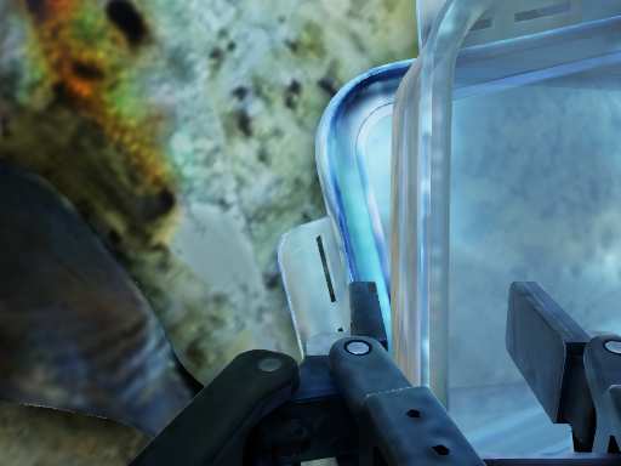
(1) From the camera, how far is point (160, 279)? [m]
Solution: 0.203 metres
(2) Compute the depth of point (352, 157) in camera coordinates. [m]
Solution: 0.211 metres
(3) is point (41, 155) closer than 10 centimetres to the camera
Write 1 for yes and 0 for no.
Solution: 0
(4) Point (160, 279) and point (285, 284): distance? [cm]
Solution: 4.4 centimetres
